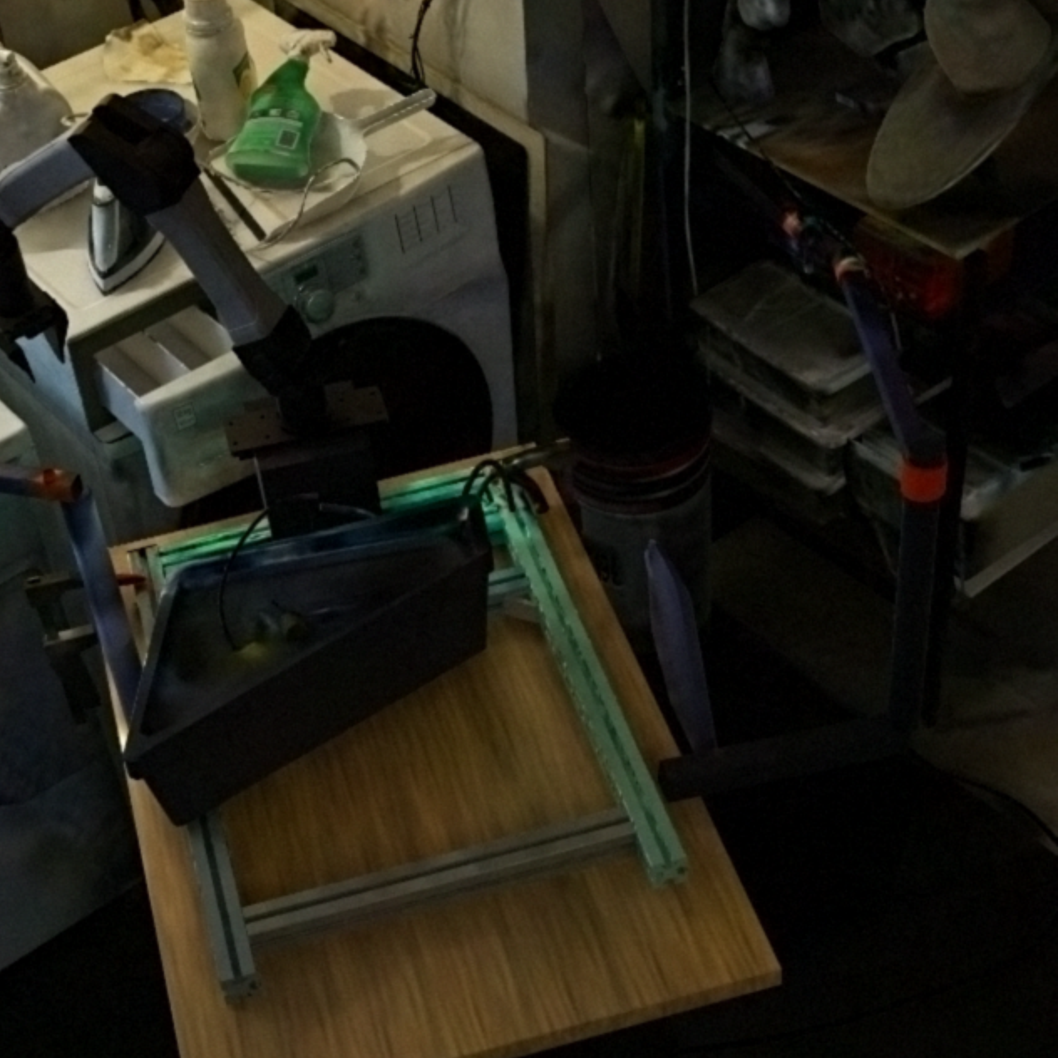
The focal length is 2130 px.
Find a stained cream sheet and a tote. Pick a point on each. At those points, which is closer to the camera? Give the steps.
Stained cream sheet: at (153, 64), depth ≈ 330.7 cm
Tote: at (399, 613), depth ≈ 237.0 cm
Compare the depths: 237.0 < 330.7
Answer: tote
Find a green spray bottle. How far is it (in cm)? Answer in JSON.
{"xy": [283, 149], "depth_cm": 300.0}
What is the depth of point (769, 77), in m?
3.163
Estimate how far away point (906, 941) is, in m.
3.231
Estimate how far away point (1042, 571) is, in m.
3.777
